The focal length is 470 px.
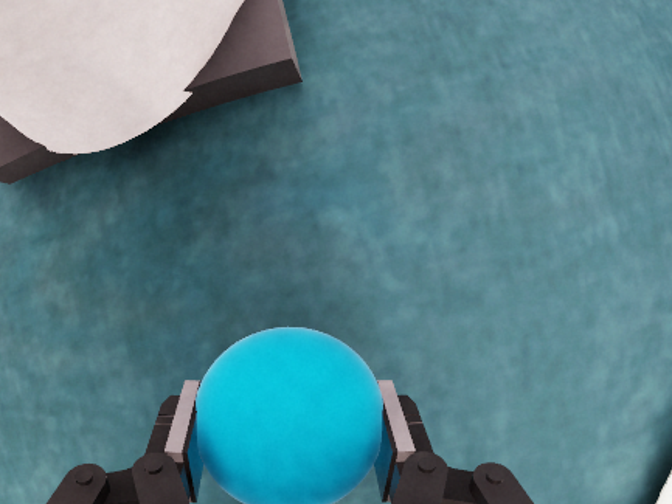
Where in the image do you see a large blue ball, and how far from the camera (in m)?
(298, 422), 0.116 m

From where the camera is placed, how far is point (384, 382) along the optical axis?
151 mm

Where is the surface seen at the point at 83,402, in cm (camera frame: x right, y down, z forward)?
(-12.9, 7.6, 20.5)

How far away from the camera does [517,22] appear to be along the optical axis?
0.194m

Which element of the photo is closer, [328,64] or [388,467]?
[388,467]

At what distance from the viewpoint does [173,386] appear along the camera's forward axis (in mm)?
201

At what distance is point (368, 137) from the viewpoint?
19.8cm

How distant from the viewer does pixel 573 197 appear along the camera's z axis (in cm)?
18.8

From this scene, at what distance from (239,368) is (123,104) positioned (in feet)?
0.382

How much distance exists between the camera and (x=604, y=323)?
183 mm

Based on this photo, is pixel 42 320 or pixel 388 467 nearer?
pixel 388 467

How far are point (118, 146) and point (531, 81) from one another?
198mm

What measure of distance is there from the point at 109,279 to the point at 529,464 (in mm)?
216

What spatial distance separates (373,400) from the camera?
0.132m

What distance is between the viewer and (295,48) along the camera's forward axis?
0.669ft

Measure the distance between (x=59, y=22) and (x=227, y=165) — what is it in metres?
0.100

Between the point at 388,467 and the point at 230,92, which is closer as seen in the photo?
the point at 388,467

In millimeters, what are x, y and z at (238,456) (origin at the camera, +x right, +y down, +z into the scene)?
(-26, 55, 115)
